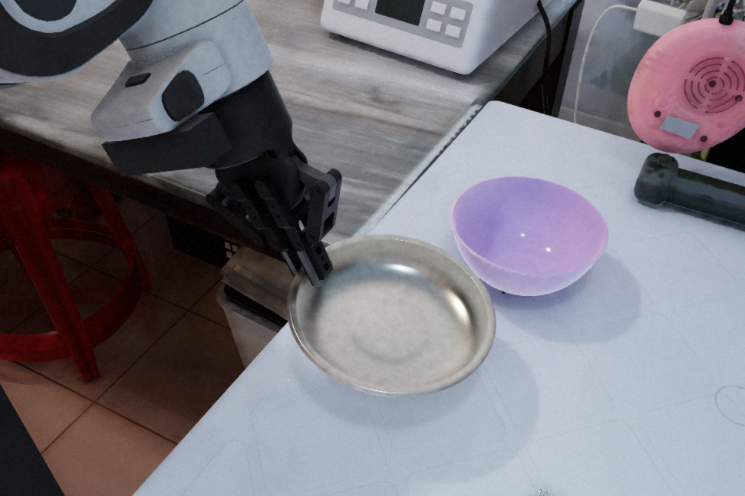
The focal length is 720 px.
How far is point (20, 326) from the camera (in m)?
1.64
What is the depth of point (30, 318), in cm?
165.5
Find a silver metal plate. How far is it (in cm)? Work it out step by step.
Location: (385, 324)
Edge pixels: (287, 315), (495, 315)
Size in the image = 495 - 287 = 208 px
True size ≈ 16.6 cm
Depth = focal length * true size / size in the image = 720 * 16.6 / 208 = 57.5 cm
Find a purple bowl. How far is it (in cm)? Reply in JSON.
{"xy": [486, 218], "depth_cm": 75.2}
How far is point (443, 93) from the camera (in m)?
0.99
